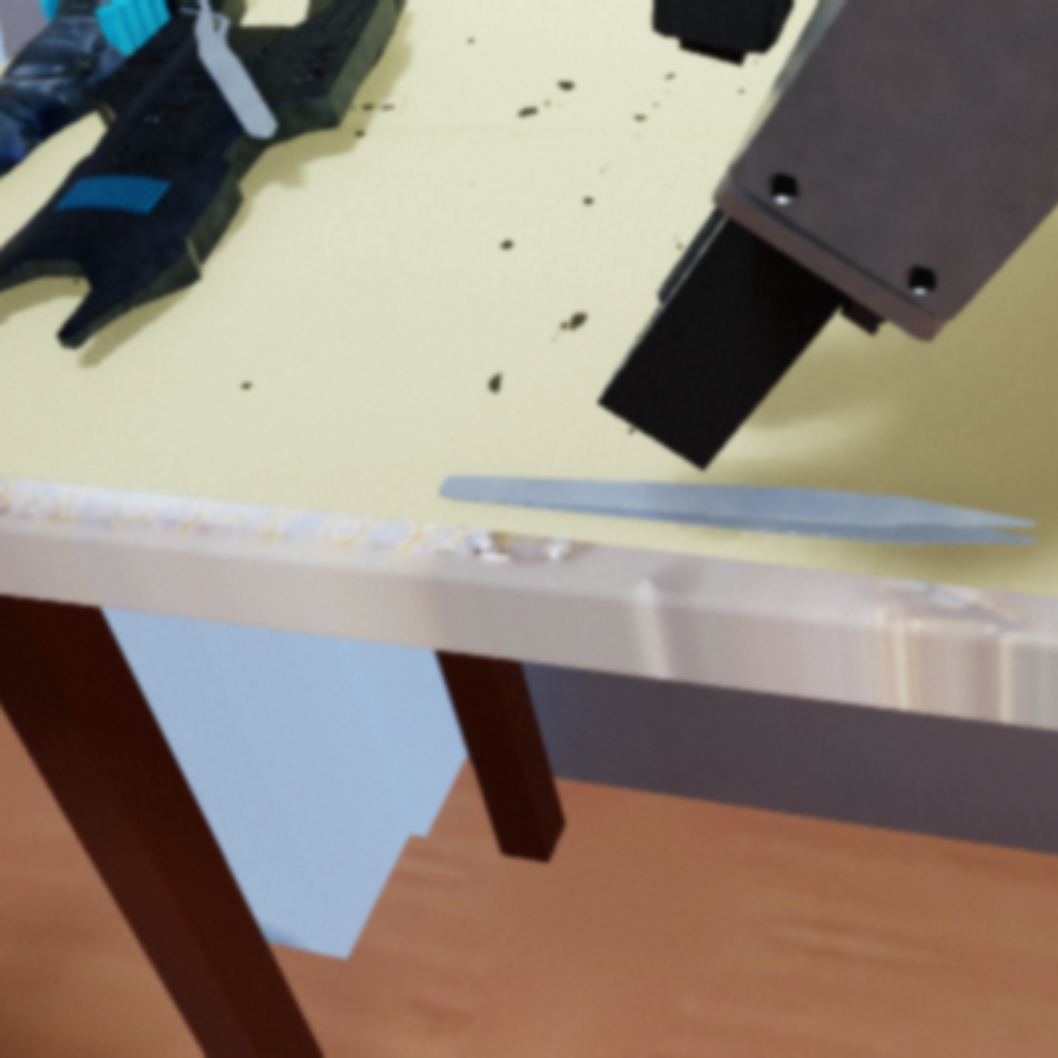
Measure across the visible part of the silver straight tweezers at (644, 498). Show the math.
True size ≈ 14.2 cm
Edges: (442, 482), (981, 527)
Apparent size = sqrt((981 - 442)^2 + (527 - 482)^2) = 541 px
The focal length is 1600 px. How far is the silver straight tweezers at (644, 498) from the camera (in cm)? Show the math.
Distance = focal length * true size / apparent size = 1600 * 14.2 / 541 = 42.0 cm
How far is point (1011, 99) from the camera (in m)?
0.232
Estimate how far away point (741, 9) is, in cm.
30.0
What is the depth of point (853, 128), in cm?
24.3
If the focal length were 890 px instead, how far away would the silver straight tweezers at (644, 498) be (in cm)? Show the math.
Distance = focal length * true size / apparent size = 890 * 14.2 / 541 = 23.4 cm
